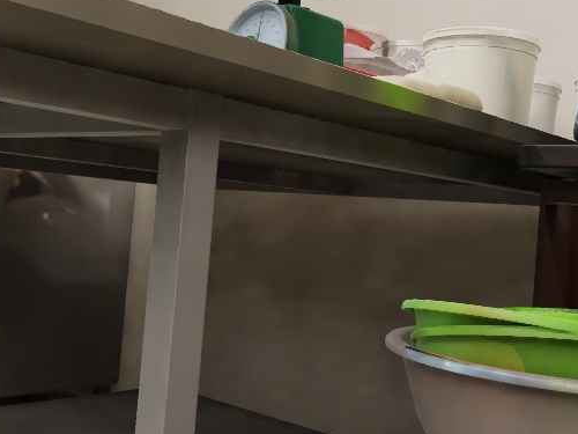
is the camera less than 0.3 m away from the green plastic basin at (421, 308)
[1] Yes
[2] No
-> 2
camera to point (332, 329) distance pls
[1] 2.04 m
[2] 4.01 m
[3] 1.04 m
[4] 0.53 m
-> 1
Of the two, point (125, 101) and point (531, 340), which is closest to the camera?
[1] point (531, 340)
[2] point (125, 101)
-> 1
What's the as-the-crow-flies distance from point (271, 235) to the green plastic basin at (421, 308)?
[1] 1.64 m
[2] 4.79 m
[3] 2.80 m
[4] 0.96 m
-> 1
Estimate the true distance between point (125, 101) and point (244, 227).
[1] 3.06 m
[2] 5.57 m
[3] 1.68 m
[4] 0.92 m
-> 3
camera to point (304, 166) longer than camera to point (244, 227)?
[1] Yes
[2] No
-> 2
